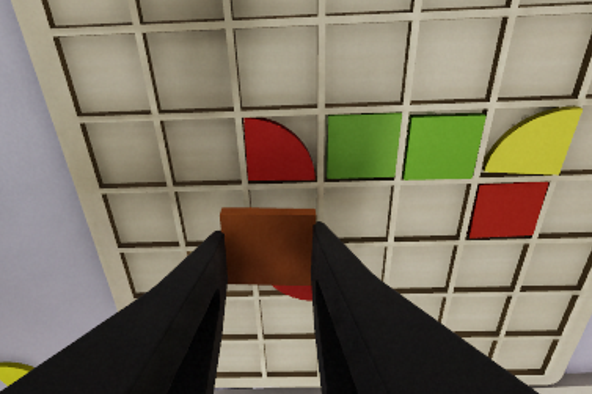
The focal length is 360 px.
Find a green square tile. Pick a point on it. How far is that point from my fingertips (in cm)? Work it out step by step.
Where the fingertips would meet: pixel (269, 245), depth ≈ 9.9 cm
Green square tile: pixel (457, 138), depth ≈ 12.3 cm
Ahead = object depth - fingertip depth = 12.3 - 9.9 = 2.4 cm
Right of the fingertips ≈ 6.4 cm
Down from the fingertips ≈ -3.0 cm
Total distance = √(ahead² + right² + down²) = √(2.4² + 6.4² + (-3.0)²) = 7.5 cm
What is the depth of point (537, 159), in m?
0.124
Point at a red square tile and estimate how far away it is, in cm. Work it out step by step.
Pixel: (490, 218)
Opposite edges: (471, 210), (541, 208)
Size in pixels = √((541 - 471)² + (210 - 208)²) = 70 px
True size ≈ 2.6 cm
Depth = focal length · true size / size in pixels = 360 · 2.6 / 70 = 13.4 cm
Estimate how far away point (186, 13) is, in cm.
11.0
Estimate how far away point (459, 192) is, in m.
0.136
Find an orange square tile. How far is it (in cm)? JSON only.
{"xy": [250, 253], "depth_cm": 9.6}
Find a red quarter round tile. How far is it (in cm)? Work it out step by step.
Pixel: (266, 142)
Opposite edges: (246, 148), (307, 148)
Size in pixels = 307 - 246 = 61 px
True size ≈ 2.1 cm
Depth = focal length · true size / size in pixels = 360 · 2.1 / 61 = 12.4 cm
